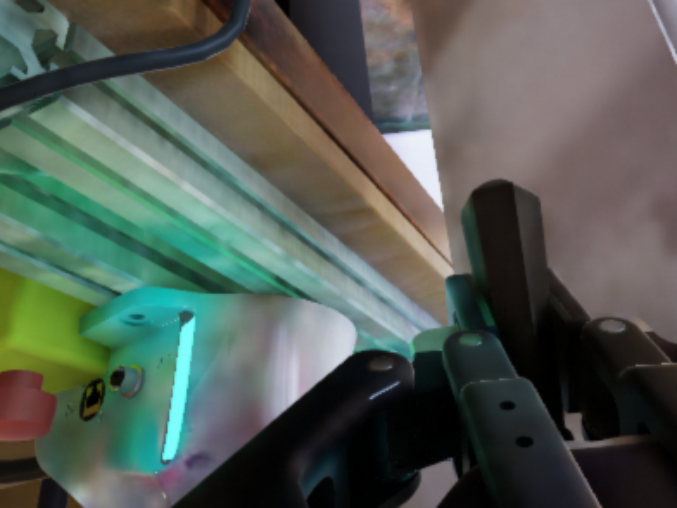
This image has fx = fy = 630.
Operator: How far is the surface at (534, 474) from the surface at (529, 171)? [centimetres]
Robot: Close to 16.3 cm.
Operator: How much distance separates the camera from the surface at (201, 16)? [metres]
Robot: 0.242 m, roughly.
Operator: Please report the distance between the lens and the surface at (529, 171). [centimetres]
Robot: Estimated at 22.7 cm.
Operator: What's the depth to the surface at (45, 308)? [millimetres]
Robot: The camera is 346 mm from the surface at (45, 308).
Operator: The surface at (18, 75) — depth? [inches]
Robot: That's 8.0 in.
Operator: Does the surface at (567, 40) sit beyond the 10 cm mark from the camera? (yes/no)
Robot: yes
